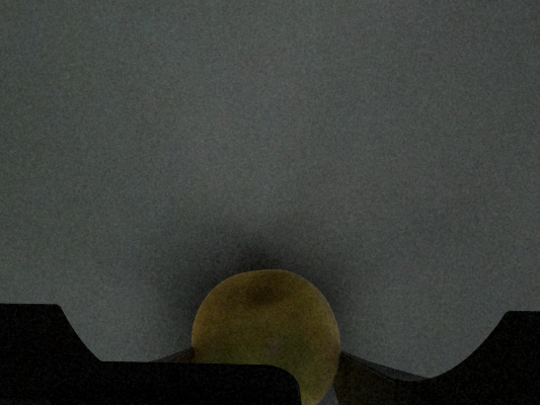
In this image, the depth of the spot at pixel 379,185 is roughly 18 centimetres.
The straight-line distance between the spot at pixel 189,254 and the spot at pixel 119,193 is 6 centimetres.
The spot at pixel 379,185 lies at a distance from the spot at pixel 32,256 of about 23 centimetres.
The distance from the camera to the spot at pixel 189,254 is 18 centimetres.
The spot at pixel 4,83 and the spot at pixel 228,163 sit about 16 centimetres from each other.
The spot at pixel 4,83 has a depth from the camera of 17 centimetres.
